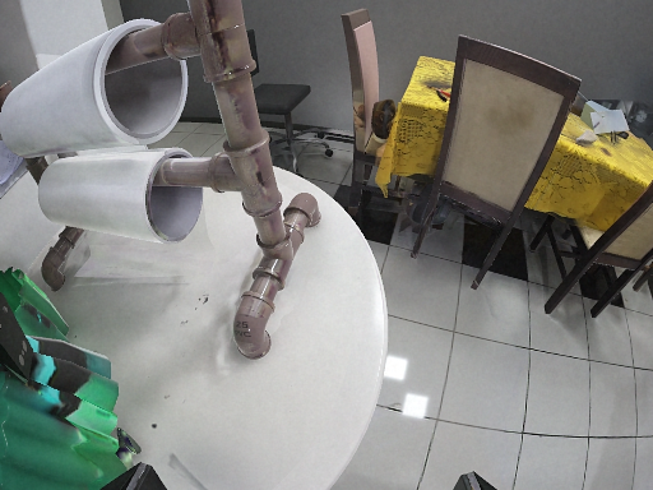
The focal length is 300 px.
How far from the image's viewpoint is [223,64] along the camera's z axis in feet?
0.472

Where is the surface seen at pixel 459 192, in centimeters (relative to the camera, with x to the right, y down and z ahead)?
(54.7, -21.7, 113.7)

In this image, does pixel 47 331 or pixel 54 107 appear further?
pixel 47 331

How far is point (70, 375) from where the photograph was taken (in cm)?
13.1

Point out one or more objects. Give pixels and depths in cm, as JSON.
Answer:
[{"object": "film roll", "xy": [163, 216], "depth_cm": 30.1}, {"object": "brown pipe stand", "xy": [244, 163], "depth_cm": 19.9}, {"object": "white roll", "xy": [146, 109], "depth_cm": 21.7}]

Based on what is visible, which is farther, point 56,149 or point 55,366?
point 56,149

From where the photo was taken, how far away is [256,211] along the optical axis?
234 millimetres

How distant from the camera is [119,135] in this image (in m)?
0.160

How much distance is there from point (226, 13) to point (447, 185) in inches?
46.44

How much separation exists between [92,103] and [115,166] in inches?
4.18

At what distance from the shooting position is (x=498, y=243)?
3.787 ft

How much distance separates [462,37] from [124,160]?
904mm

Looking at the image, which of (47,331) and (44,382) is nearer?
(44,382)

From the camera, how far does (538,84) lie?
623 millimetres

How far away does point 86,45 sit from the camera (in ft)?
0.430

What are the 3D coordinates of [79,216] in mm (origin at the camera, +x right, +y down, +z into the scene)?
(-265, -31, 245)

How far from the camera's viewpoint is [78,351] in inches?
6.20

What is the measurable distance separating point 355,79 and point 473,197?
0.683 metres
